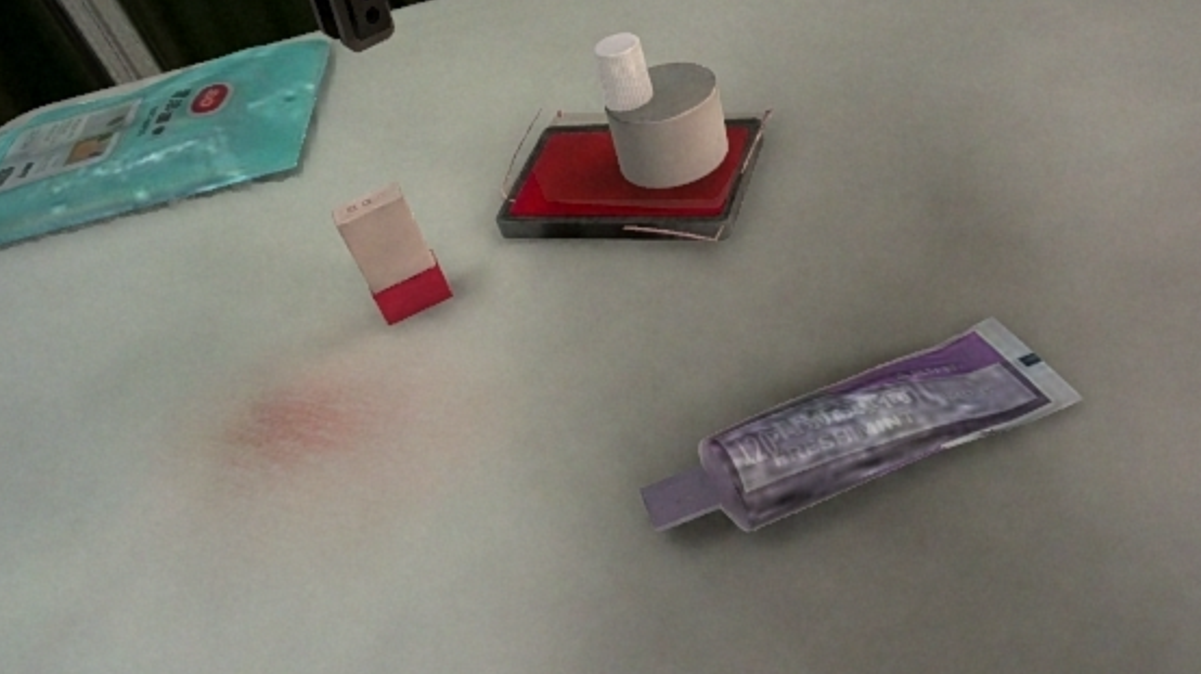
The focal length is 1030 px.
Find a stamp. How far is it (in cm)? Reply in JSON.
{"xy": [365, 232], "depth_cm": 47.7}
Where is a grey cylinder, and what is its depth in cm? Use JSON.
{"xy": [668, 139], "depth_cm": 47.5}
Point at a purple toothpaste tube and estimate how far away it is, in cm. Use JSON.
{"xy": [937, 380], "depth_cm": 38.2}
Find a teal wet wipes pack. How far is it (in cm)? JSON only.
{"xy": [237, 122], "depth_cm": 67.5}
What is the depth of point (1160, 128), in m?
0.454
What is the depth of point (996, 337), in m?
0.399
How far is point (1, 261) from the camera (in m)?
0.678
